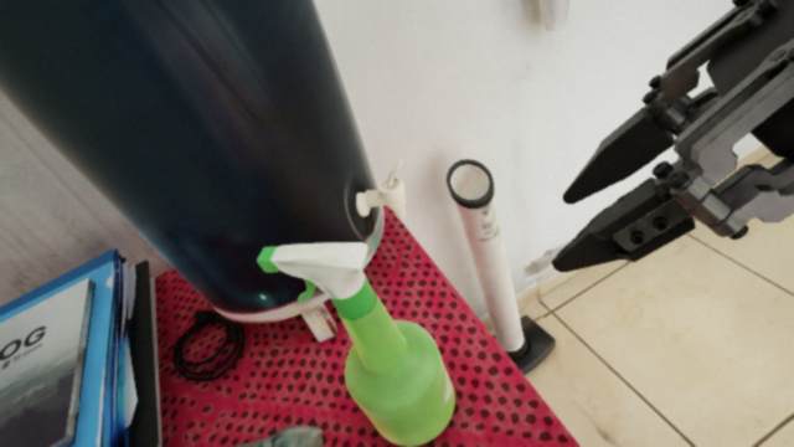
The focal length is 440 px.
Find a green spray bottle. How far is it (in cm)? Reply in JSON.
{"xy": [393, 355], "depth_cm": 33.6}
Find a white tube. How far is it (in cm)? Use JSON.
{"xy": [484, 236], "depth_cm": 87.0}
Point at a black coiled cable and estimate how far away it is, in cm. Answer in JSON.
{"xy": [205, 316], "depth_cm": 57.9}
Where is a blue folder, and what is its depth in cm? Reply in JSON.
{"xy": [122, 422], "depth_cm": 42.4}
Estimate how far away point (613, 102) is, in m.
1.03
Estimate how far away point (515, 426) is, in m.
0.38
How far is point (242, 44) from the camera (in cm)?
30.8
